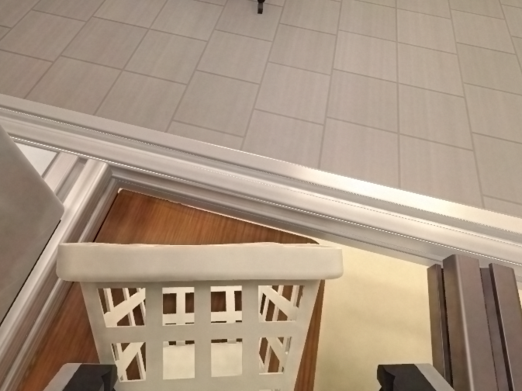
In the wrist-mounted camera's picture, how far above or below the tool's aim does the spot at (141, 237) appear?
Up by 1mm.
The spot at (141, 237): how far in front of the fingers, along the direction the hand points?
A: 77mm
B: 158mm
B
Compute the distance along the gripper's forward axis from the finger tips to the spot at (209, 376).
17mm.
